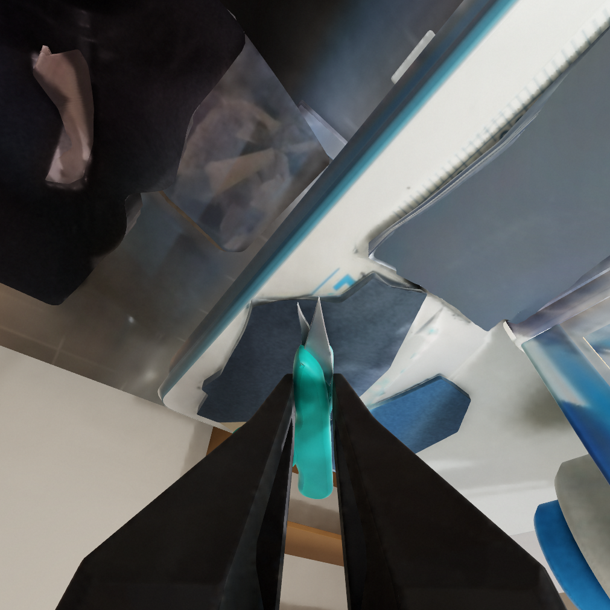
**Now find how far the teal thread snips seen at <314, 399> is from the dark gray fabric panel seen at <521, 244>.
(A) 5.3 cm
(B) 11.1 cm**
B

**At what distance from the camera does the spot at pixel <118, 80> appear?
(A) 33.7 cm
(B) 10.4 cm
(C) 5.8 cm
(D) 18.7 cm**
A

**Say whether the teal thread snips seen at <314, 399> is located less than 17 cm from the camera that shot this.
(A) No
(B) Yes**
B

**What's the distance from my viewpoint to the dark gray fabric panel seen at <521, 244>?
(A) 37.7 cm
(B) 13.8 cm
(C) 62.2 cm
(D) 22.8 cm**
B

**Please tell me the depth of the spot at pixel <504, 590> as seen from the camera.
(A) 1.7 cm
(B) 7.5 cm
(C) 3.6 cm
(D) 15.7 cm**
C

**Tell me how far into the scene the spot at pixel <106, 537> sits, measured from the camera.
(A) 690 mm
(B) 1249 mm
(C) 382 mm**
B

